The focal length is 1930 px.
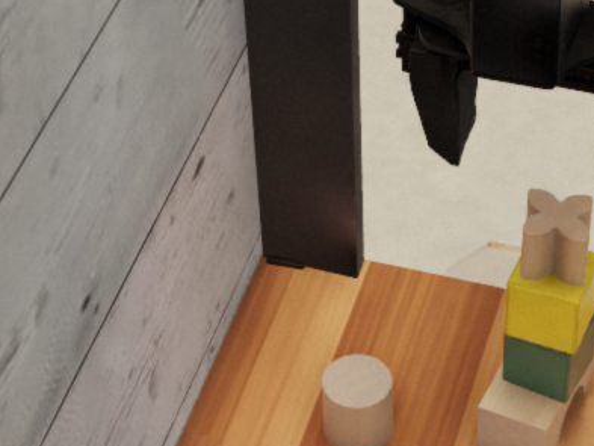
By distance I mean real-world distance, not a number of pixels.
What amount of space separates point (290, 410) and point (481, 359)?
84 millimetres

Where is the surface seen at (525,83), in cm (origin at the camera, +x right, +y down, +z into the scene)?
(7.3, -4.4, 61.4)

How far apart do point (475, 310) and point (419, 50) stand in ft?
0.683

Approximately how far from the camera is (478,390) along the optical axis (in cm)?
80.0

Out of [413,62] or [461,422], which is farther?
[461,422]

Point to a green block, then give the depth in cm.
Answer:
(529,371), 75.2 cm

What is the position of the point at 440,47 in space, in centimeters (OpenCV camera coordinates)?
(4.8, -5.8, 64.1)

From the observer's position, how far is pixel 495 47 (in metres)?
0.609

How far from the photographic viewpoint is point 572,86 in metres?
0.649

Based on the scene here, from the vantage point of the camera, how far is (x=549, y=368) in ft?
2.442

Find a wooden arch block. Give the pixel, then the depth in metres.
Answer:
(517, 410), 0.754 metres

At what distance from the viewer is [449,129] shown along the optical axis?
67.2cm

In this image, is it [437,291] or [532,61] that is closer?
[532,61]

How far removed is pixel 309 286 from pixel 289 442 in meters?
0.087

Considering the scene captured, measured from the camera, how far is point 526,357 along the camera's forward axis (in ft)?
2.451

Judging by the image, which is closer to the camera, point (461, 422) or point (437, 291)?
point (461, 422)

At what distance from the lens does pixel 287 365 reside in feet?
2.671

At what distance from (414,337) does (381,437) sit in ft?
0.202

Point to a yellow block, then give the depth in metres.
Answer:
(528, 316), 0.728 metres

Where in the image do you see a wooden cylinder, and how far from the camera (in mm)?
(352,401), 759 mm

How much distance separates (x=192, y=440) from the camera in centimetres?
78.7
